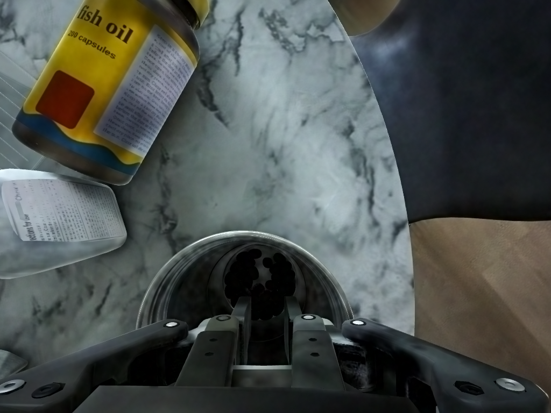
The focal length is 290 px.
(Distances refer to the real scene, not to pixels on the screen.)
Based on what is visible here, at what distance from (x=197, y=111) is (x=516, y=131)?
15.64 inches

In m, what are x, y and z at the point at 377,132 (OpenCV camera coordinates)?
(0.090, -0.066, 0.257)

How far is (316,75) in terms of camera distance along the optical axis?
260 millimetres

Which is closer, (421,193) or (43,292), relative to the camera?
(43,292)

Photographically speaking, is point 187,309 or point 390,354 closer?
point 390,354

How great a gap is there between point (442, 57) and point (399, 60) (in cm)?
7.9

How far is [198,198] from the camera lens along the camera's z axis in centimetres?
25.5

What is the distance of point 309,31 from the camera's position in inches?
10.29

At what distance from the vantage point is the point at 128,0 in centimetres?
18.1

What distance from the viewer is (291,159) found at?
10.08 inches

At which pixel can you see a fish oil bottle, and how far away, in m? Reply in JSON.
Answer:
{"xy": [105, 47], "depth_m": 0.180}

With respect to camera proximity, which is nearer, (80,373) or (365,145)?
(80,373)

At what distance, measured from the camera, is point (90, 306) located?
25.1 cm

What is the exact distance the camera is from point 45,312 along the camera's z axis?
25.1 centimetres

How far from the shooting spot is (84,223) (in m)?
0.19

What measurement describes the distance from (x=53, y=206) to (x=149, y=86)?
96 mm

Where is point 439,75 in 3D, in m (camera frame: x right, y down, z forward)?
(0.266, -0.212, 0.473)

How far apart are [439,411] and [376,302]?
19.0cm
